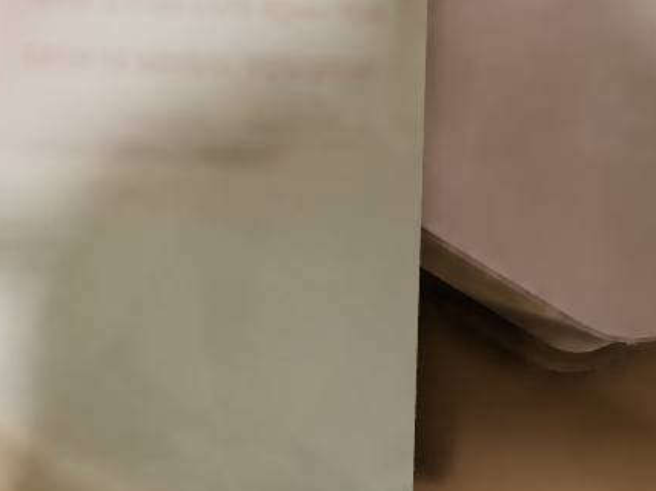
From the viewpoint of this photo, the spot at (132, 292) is 0.112 meters away.
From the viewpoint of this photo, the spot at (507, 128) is 0.119 meters away.
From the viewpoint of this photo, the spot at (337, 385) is 0.111 meters away.
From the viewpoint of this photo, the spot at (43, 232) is 0.113 meters away.
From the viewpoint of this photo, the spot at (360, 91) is 0.118 meters away.
